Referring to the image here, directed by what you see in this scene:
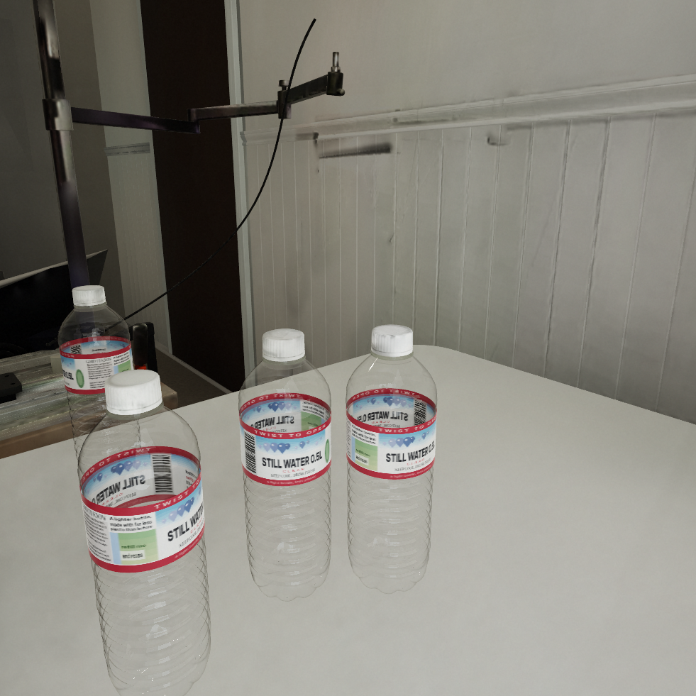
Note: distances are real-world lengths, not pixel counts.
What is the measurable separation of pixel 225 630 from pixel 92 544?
136mm

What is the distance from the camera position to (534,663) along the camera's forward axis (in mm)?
360

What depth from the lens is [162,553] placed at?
290mm

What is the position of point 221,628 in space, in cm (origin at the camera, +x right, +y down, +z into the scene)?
(-8.8, 19.2, 38.1)

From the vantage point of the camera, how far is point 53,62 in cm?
84.9

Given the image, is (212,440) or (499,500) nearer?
(499,500)

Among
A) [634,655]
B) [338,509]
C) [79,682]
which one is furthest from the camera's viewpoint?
[338,509]

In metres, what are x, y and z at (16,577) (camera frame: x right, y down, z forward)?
(-0.257, 0.177, 0.423)

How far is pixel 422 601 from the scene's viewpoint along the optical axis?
0.407m

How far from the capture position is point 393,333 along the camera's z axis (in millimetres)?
366

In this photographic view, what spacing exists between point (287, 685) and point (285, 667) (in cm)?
1.3

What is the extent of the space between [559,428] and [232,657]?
45.9 cm

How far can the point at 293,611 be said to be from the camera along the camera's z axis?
1.301ft

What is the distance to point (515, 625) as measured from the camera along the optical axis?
38.8 centimetres

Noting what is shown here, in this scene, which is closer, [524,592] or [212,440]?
[524,592]

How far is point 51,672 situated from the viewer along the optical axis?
0.347m

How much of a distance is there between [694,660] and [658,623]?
0.030 metres
